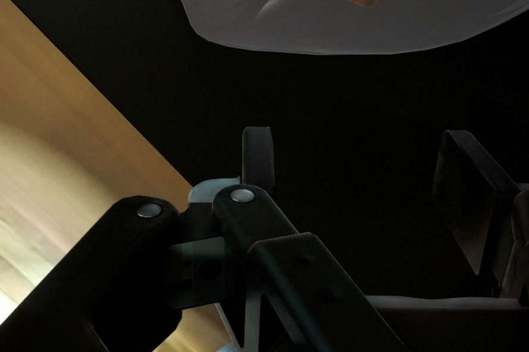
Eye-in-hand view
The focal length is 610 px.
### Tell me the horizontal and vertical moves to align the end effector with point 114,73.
left by 79 mm, up by 1 mm

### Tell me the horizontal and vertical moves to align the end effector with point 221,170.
left by 38 mm, down by 41 mm

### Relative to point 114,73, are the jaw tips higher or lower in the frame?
lower

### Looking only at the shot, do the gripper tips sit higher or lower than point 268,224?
higher

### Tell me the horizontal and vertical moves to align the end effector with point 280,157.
left by 13 mm, down by 35 mm

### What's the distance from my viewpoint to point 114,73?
236 mm

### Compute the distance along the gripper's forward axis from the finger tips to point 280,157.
73 mm

